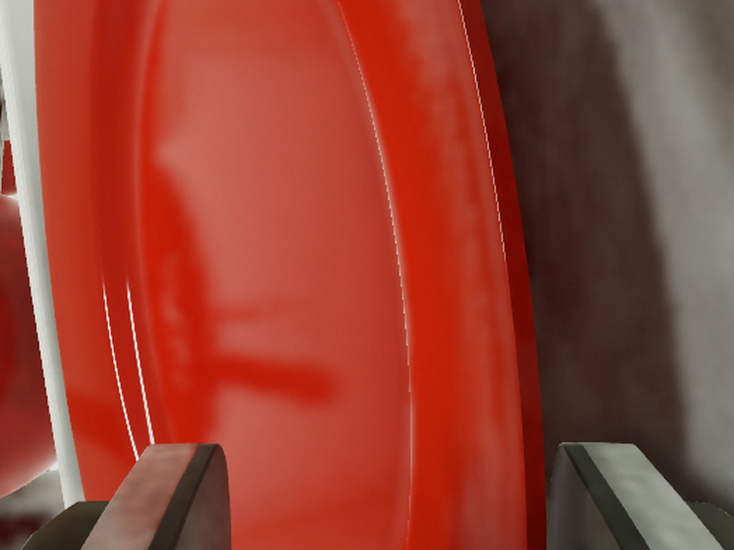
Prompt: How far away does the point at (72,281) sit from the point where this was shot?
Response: 27.2 centimetres

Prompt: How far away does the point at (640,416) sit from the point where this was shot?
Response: 8.2 centimetres

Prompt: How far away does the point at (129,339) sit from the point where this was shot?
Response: 25.6 centimetres

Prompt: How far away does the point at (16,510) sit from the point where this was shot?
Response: 45.5 centimetres

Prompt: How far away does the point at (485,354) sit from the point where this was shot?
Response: 6.5 centimetres

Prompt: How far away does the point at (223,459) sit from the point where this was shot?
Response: 7.3 centimetres

